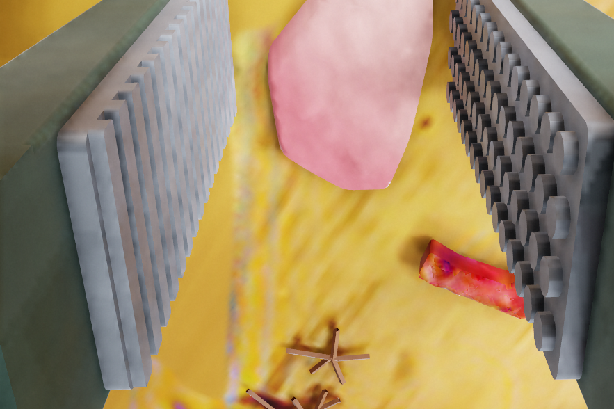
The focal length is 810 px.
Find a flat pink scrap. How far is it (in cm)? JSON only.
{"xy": [378, 24], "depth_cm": 11.9}
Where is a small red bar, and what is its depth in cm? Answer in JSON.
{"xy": [485, 282], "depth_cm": 14.2}
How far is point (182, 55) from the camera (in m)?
0.08
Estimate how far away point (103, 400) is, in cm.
6.3
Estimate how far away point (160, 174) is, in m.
0.07
